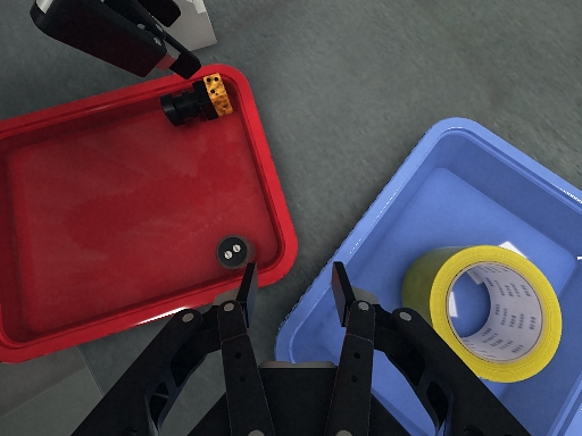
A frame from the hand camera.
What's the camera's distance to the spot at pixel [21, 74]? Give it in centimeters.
That's 28.6 centimeters.
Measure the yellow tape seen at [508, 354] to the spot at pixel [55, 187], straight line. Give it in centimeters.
That's roughly 48.8 centimeters.
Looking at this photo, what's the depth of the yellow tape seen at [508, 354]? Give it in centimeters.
18.6 centimeters or so.
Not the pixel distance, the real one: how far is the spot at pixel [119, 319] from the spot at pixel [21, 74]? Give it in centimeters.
Somewhere around 34.5 centimeters.
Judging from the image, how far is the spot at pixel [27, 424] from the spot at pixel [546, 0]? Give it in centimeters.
roughly 189.0 centimeters
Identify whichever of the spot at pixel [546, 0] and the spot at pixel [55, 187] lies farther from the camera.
The more distant is the spot at pixel [546, 0].
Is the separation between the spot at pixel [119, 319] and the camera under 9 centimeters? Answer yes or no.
no
